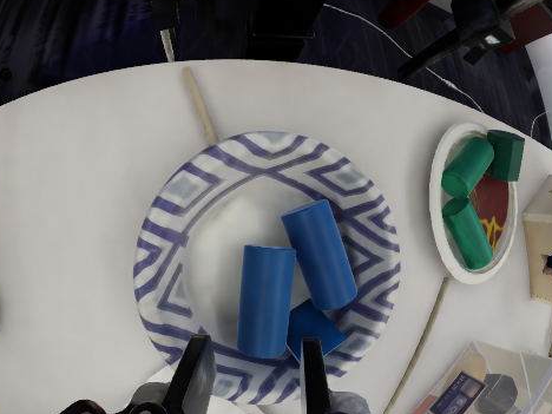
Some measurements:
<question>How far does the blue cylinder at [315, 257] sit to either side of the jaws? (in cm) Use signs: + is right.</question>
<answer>2.8</answer>
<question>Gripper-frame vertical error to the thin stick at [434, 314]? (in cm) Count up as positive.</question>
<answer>-5.1</answer>
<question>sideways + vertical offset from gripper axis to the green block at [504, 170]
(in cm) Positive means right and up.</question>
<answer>[20.8, 8.1]</answer>
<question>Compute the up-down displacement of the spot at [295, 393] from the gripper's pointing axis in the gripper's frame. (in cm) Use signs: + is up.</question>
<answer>-5.3</answer>
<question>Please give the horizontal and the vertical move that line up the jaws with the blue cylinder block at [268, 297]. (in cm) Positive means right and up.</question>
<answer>[0.3, 0.4]</answer>
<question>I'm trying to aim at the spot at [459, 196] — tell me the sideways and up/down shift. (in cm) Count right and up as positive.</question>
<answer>[15.2, 5.3]</answer>
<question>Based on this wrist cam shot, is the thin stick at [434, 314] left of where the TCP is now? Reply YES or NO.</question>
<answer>NO</answer>
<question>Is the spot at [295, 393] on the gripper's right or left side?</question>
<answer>right</answer>
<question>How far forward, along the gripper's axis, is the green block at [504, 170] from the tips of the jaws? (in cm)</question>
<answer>10.6</answer>
